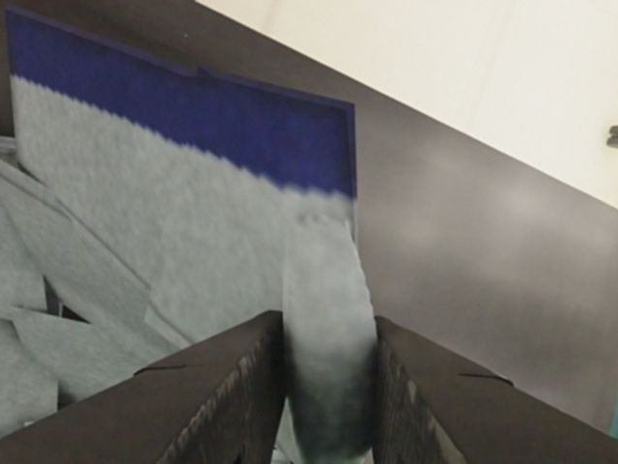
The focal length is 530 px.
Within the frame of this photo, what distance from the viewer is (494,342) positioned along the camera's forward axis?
1.246 ft

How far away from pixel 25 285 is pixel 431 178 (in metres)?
0.24

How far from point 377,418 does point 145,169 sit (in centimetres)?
8.1

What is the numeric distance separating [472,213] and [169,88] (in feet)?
0.95

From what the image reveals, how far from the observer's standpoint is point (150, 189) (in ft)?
0.41

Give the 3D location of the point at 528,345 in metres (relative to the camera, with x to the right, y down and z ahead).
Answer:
(0.166, 0.086, 0.389)

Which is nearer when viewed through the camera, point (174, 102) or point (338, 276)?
point (338, 276)

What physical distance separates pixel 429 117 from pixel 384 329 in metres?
0.29

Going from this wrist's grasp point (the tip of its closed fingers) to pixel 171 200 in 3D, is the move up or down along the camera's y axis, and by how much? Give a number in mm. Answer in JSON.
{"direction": "up", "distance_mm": 29}

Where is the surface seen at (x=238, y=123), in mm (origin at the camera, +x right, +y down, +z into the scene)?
(-13, -20, 98)

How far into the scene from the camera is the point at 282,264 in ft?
0.29

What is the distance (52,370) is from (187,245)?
17.0 centimetres

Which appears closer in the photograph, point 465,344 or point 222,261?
point 222,261

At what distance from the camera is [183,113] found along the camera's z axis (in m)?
0.11

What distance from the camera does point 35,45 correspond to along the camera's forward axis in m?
0.14

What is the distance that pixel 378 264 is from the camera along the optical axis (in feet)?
1.13

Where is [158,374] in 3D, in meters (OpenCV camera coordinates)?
(-0.017, 0.016, 0.061)

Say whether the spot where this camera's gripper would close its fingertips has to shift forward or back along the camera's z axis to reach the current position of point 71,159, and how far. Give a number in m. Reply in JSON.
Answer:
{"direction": "forward", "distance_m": 0.058}

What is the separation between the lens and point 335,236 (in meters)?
0.08

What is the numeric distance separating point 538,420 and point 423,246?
0.31 meters

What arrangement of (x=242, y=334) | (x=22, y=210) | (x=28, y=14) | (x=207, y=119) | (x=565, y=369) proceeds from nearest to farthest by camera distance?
(x=242, y=334) → (x=207, y=119) → (x=28, y=14) → (x=22, y=210) → (x=565, y=369)

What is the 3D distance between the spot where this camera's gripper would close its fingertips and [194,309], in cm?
4.0

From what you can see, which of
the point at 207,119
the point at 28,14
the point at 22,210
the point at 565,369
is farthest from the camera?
the point at 565,369

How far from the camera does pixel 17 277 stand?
21.3 centimetres

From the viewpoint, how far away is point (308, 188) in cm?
8.8

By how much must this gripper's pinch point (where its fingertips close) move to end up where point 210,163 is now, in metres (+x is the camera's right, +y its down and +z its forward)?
(-0.022, -0.035, 0.013)

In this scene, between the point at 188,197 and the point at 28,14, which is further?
the point at 28,14
